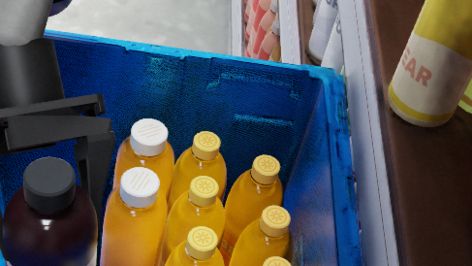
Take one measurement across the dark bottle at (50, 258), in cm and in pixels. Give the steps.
Real size ≈ 6.0 cm
Edge pixels: (8, 258), (95, 258)
Size in the image = 95 − 8 = 87 px
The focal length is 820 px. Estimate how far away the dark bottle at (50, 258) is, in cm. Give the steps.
Distance from the camera = focal length × real size / size in the image = 820 × 6.0 / 87 = 56.6 cm
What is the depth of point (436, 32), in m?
0.739
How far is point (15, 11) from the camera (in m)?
0.551
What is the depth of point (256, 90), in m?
0.896
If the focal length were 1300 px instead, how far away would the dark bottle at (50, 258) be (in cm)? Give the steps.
Distance from the camera = focal length × real size / size in the image = 1300 × 6.0 / 87 = 89.7 cm
